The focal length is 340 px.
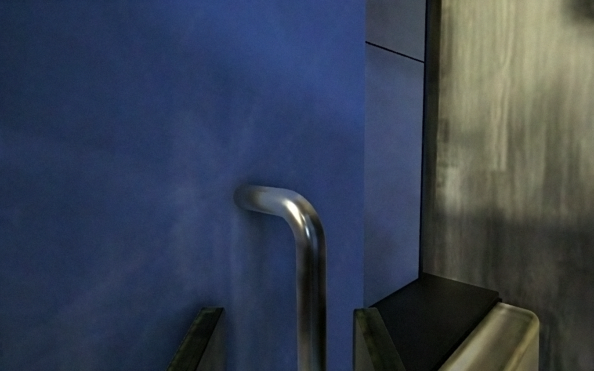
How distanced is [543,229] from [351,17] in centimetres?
67.7

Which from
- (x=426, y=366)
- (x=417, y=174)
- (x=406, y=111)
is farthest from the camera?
(x=417, y=174)

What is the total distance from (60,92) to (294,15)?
0.08 meters

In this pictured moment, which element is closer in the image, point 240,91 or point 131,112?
point 131,112

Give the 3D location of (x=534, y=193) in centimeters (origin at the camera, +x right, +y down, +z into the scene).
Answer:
(44.8, 1.5, 63.9)

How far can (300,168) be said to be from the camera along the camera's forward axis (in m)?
0.13

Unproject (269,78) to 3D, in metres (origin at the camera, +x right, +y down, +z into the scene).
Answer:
(-0.009, -0.036, 0.114)

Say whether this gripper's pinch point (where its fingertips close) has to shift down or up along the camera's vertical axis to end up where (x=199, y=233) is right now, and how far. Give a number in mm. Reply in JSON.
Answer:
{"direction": "up", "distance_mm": 32}

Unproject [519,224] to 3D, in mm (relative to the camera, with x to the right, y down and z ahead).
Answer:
(434, 76, 661)

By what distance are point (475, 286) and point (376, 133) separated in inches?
15.81

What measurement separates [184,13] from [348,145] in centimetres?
8.2

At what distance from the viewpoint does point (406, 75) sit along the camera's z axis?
2.133ft

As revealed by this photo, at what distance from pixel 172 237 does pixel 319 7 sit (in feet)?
0.32

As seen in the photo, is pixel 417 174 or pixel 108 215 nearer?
pixel 108 215

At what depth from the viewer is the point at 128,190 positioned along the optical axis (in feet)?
0.28

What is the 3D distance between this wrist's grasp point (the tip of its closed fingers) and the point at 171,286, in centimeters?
3.8

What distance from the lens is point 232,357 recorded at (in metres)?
0.11

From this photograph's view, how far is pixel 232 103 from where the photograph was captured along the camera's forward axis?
10.5cm

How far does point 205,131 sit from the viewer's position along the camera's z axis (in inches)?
3.89

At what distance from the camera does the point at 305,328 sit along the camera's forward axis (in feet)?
0.29

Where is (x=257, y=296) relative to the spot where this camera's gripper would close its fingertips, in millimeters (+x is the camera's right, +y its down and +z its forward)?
(-11, -7, 14)

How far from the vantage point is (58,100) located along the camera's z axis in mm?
74

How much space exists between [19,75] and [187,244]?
0.179ft

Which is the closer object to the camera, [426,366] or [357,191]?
[357,191]

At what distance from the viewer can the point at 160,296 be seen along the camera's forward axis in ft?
0.31

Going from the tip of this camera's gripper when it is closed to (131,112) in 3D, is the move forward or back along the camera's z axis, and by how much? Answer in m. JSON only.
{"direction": "back", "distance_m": 0.018}

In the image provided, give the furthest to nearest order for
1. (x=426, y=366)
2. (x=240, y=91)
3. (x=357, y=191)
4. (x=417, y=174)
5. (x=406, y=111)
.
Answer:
(x=417, y=174)
(x=406, y=111)
(x=426, y=366)
(x=357, y=191)
(x=240, y=91)
